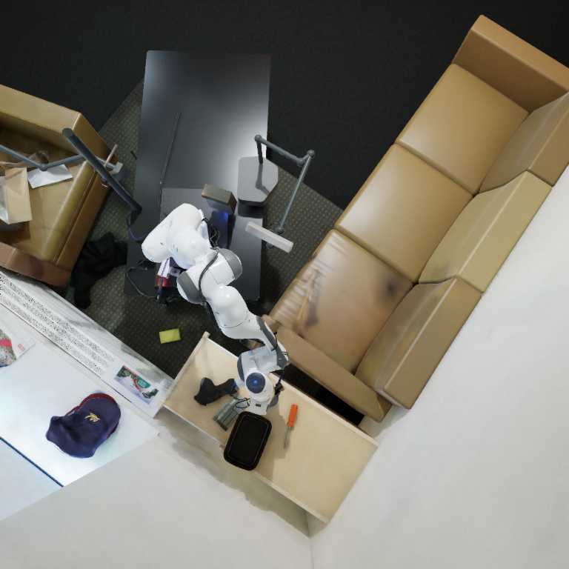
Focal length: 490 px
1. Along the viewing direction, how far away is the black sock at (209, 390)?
2.08 meters
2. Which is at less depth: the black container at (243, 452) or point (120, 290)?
the black container at (243, 452)
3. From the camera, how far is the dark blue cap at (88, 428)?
1.93 meters
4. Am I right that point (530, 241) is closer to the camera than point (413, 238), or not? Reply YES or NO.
YES
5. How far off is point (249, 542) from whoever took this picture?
1.63 meters
